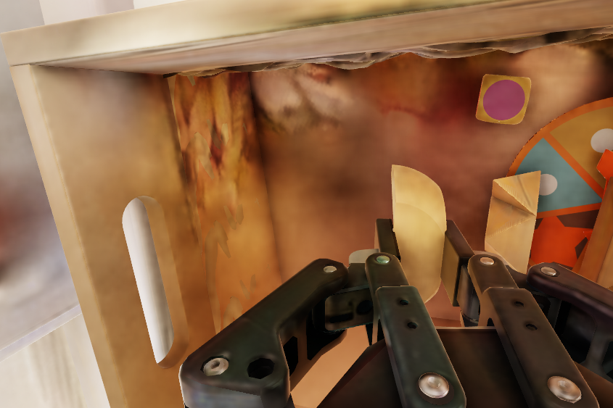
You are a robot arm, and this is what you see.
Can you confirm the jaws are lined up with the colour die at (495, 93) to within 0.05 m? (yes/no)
no
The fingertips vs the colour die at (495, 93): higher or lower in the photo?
Lower.
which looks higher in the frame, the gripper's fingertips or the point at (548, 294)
The gripper's fingertips.
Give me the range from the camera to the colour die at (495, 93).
About 0.156 m.
